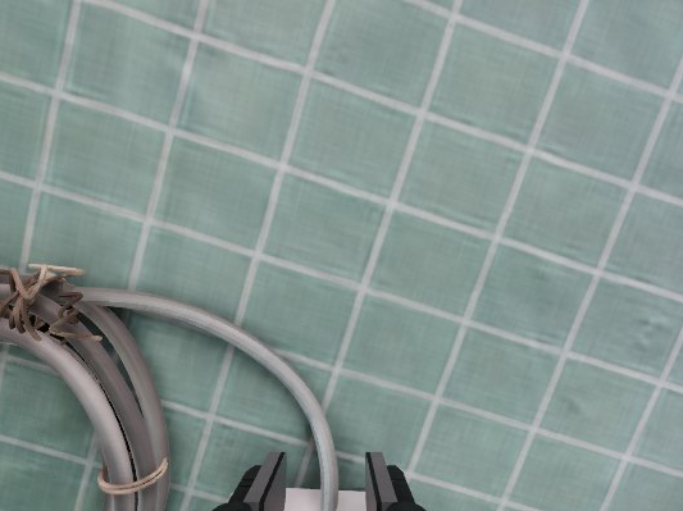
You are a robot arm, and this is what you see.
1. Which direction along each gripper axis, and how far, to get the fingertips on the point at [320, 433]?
The fingertips will meet the point at [320, 433] after a gripper-frame move of 2 millimetres left, 15 millimetres up and 10 millimetres forward.
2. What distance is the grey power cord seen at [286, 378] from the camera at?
The grey power cord seen at [286, 378] sits about 141 millimetres away.
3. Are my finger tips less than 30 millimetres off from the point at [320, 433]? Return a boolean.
True
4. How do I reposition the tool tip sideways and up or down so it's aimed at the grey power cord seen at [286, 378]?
Shift 17 millimetres left and 39 millimetres up.
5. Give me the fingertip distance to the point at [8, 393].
148 millimetres in a straight line.
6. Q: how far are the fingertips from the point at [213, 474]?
Roughly 60 millimetres.
